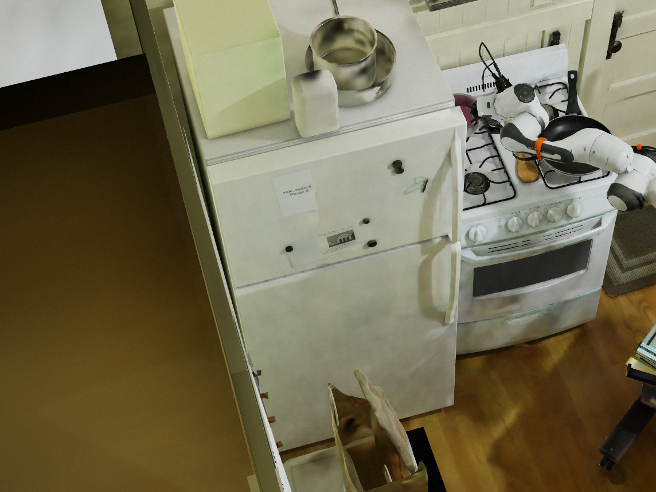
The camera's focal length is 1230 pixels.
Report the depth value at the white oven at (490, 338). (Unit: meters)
4.73 m
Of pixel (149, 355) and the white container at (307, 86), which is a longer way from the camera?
The white container at (307, 86)
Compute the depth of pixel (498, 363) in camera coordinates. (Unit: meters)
4.85 m
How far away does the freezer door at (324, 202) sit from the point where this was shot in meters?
3.50 m
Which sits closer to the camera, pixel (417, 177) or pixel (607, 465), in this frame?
Pixel (417, 177)
